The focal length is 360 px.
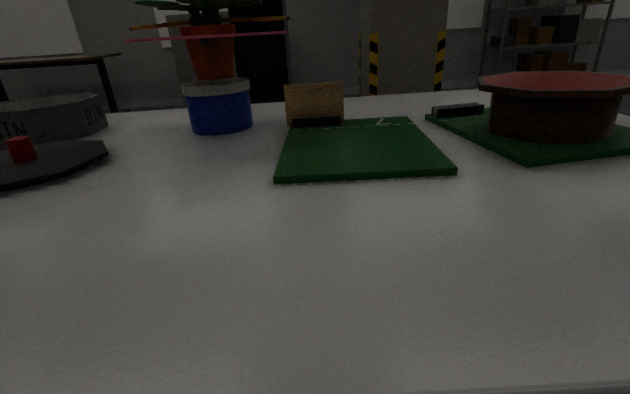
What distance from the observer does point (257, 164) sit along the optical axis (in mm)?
355

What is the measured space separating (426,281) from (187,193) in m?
0.21

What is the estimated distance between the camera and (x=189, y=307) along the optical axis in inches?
6.77

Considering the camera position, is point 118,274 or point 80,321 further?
point 118,274

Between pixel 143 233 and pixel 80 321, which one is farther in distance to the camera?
pixel 143 233

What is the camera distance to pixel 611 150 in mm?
309

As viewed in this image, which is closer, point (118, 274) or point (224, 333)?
point (224, 333)

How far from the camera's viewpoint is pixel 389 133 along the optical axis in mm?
400

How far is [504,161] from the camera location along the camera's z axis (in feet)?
1.05

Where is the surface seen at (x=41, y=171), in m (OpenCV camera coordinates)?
(-0.259, -0.024, 0.342)

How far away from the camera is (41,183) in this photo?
0.34 metres

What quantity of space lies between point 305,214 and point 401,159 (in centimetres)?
11.7

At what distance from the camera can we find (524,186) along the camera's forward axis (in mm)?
271

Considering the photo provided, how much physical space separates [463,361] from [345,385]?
0.148 feet

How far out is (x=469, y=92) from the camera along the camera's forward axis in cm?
63.8

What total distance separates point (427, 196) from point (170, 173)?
0.779ft

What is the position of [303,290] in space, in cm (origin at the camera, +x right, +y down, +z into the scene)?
(-0.5, 4.6, 17.8)
